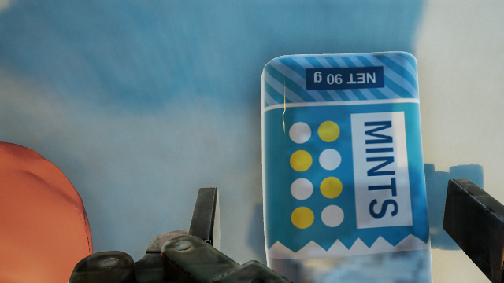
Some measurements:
(1) Quick sanity check: is point x=357, y=2 closer than 2 inches to the end effector tips? Yes or no?
Solution: No.
(2) Quick sanity check: is point x=209, y=179 closer than 1.3 inches to the end effector tips? Yes or no?
Solution: No.
(3) Quick sanity check: is point x=125, y=228 closer than 6.1 inches to the end effector tips? Yes or no?
Solution: Yes.
